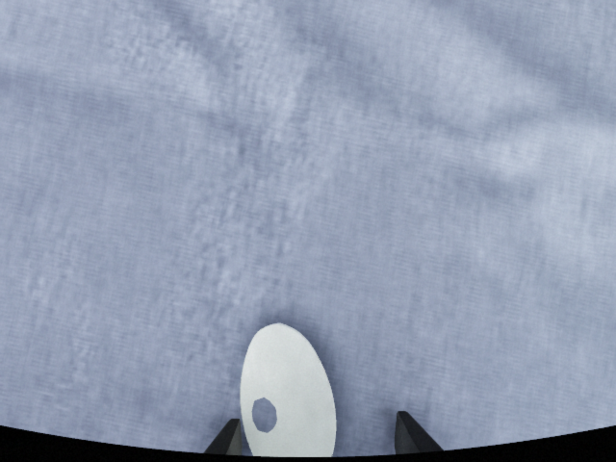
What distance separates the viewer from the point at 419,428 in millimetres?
115

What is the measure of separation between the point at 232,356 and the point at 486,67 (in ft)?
0.430

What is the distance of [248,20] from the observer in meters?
0.140

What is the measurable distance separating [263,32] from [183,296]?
94mm

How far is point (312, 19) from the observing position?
0.140 meters

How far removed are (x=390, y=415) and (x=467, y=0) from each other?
144mm

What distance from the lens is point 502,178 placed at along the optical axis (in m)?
0.139

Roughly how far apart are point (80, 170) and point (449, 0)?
0.457 ft

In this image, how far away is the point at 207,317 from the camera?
0.135 m

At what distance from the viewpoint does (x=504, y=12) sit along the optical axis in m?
0.141

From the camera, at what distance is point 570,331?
0.137 m

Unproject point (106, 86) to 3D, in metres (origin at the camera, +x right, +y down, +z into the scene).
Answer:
(-0.068, -0.049, 0.137)

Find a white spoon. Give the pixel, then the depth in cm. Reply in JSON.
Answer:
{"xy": [287, 359], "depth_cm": 12.9}

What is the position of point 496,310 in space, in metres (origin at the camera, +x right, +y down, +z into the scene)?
(0.063, 0.027, 0.137)

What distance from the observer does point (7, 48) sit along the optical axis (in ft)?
0.448
